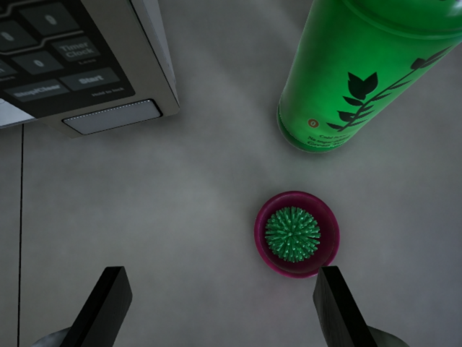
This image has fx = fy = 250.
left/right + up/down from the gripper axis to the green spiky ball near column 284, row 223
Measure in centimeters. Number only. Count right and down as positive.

+4.2, +2.2

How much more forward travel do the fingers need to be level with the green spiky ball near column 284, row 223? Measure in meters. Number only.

0.053

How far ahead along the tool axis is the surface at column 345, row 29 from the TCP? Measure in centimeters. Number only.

2.9

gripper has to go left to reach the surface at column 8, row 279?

Yes.

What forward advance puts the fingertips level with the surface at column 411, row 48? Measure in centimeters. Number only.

1.8

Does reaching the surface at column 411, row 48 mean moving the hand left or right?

right

